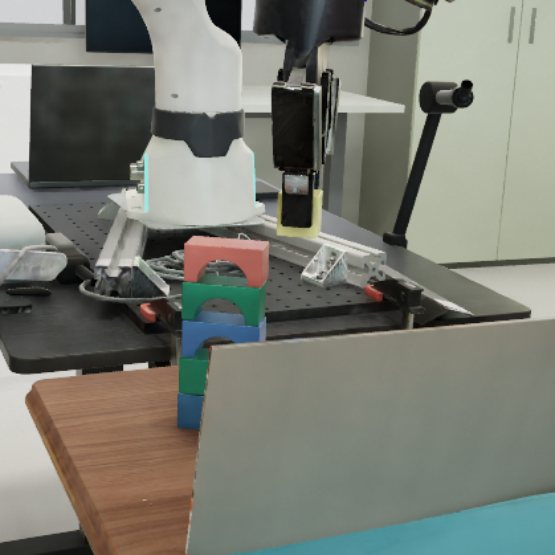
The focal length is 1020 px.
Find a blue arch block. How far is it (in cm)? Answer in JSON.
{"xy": [236, 334], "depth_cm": 76.6}
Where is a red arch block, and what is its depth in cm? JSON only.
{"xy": [195, 262], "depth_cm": 76.0}
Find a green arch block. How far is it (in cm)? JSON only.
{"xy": [240, 289], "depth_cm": 75.7}
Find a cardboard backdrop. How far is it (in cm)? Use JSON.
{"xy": [270, 456], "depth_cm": 54.6}
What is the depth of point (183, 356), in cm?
77.9
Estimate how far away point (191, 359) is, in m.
0.775
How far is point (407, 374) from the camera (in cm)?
55.2
